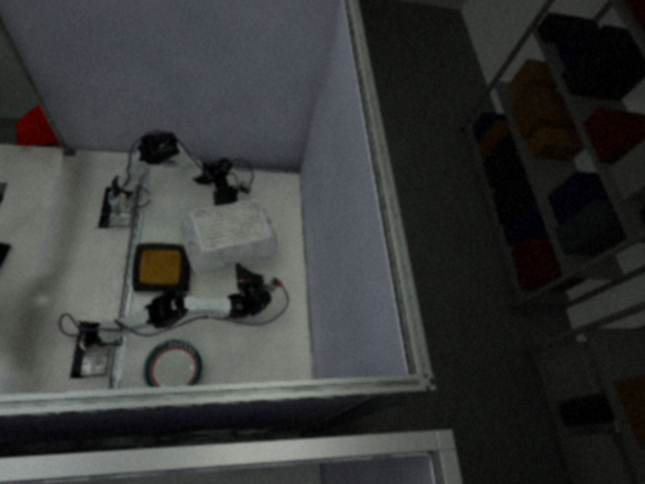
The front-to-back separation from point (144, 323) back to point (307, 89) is 0.33 m.
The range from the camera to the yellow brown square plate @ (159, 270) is 1.67 m.
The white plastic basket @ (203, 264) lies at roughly 1.54 m from the camera.
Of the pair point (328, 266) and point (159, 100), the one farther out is point (159, 100).
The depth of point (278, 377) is 1.58 m.
